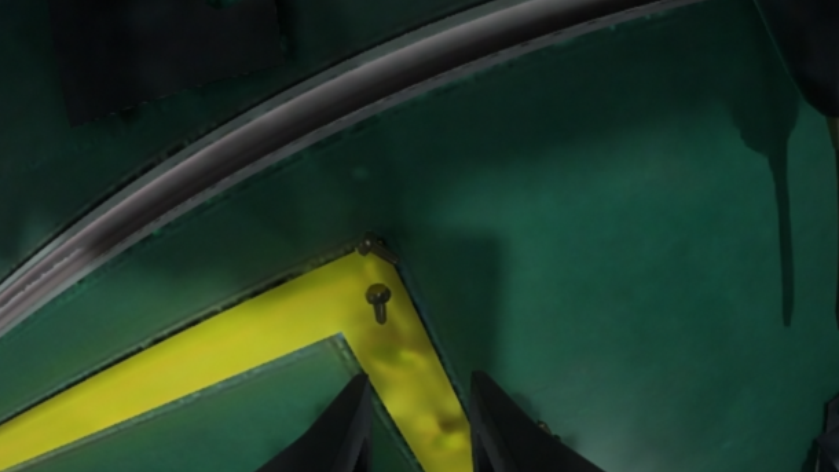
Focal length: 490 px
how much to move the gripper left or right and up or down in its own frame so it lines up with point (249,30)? Left 3.9 cm, up 8.1 cm
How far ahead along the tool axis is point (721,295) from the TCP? 3.0 cm
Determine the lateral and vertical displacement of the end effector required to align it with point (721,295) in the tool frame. Right 9.8 cm, up 0.9 cm
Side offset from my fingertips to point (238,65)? Left 4.2 cm
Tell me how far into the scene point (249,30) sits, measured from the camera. 9.6 cm
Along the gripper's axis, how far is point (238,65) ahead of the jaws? 2.7 cm
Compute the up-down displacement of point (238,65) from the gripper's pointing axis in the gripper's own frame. Up 7.3 cm
